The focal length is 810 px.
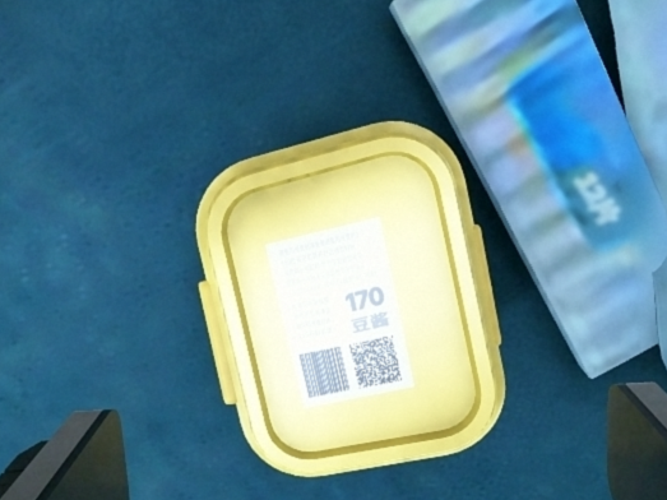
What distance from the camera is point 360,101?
0.886 feet

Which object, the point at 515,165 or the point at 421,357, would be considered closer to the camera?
the point at 421,357

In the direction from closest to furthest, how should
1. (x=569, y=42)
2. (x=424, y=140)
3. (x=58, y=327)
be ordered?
(x=424, y=140) < (x=569, y=42) < (x=58, y=327)

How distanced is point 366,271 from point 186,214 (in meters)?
0.082

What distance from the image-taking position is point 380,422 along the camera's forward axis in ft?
0.762

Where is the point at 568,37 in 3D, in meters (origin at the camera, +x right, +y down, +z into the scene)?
(0.073, -0.066, 0.251)

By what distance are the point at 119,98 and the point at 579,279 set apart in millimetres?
164

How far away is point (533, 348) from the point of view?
0.937ft

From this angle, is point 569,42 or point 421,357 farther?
point 569,42

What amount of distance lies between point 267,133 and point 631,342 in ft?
0.460

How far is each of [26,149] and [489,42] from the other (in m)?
0.157

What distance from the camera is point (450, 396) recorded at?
0.756 ft

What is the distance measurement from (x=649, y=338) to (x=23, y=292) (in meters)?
0.214

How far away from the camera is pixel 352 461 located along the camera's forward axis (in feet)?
0.761

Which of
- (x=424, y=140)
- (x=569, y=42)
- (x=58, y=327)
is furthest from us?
(x=58, y=327)

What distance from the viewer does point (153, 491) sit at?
0.977 feet

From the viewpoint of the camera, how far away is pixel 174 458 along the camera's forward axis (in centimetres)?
29.5

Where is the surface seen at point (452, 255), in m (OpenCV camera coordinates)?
(0.032, 0.002, 0.221)

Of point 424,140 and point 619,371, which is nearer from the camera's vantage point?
point 424,140

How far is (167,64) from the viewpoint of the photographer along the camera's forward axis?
0.269 meters

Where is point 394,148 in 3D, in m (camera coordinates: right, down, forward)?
(0.016, -0.027, 0.215)

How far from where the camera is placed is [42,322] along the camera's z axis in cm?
28.6

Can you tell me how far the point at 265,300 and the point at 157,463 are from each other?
0.105 metres
